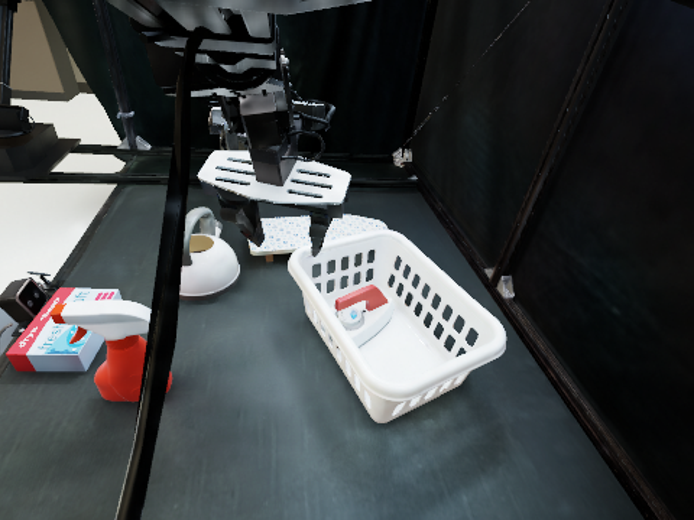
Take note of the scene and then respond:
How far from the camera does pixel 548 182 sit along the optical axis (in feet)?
1.847

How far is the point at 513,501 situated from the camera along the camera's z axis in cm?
41.6

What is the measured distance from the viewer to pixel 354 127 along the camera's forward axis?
3.565ft

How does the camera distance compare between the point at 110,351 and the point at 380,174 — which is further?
the point at 380,174

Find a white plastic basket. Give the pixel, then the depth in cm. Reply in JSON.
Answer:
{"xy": [402, 364], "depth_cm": 54.4}

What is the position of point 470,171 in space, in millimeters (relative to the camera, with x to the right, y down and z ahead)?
(264, -189, 803)

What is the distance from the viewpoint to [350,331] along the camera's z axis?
1.807 feet

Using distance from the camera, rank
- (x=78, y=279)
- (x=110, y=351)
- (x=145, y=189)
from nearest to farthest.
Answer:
(x=110, y=351)
(x=78, y=279)
(x=145, y=189)

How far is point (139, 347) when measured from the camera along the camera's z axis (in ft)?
1.412

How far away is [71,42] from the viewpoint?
3.015ft

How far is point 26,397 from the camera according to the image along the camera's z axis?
46.1 centimetres

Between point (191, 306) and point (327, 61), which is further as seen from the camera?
point (327, 61)

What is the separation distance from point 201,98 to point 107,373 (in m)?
0.328

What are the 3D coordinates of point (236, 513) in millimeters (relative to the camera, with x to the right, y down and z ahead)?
(-110, 254, 385)

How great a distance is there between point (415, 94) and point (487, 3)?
0.326 metres

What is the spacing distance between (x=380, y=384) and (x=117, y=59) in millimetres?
961

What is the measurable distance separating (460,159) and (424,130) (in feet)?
0.766

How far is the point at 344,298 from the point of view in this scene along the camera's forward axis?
0.535 meters
